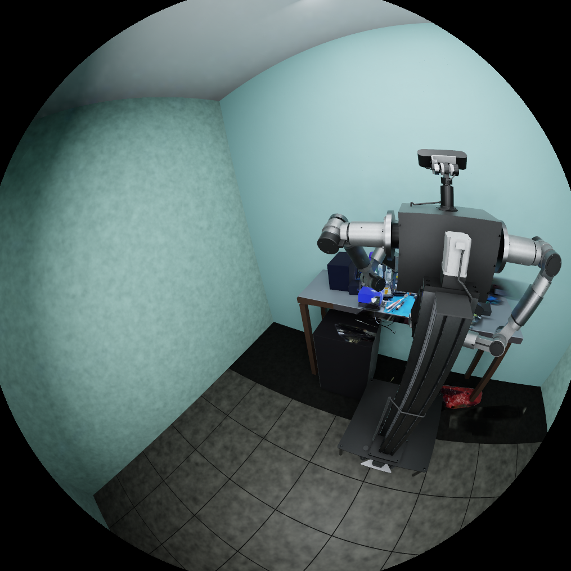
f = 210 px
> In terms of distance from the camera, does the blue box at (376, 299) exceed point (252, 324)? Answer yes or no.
No
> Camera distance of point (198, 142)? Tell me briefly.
Roughly 1297 millimeters.
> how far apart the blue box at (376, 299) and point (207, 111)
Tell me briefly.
Best guess: 1983 millimeters.
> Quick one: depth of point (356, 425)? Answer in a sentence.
Its depth is about 896 millimeters.
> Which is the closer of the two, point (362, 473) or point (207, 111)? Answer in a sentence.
Point (362, 473) is closest.
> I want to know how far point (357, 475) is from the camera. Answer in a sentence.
It's 829 millimeters away.
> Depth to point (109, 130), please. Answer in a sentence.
That's 708 millimeters.
